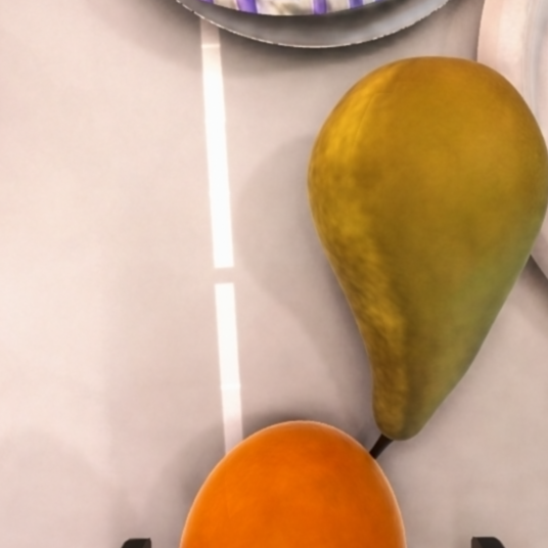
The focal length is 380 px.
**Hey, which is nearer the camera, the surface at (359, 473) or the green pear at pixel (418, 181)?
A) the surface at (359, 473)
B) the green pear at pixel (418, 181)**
B) the green pear at pixel (418, 181)

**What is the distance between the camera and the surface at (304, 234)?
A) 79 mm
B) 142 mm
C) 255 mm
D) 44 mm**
B) 142 mm

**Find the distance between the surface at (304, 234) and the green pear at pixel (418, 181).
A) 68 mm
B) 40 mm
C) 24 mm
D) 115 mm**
A) 68 mm

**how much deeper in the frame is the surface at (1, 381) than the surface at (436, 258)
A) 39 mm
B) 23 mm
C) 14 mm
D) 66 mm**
D) 66 mm

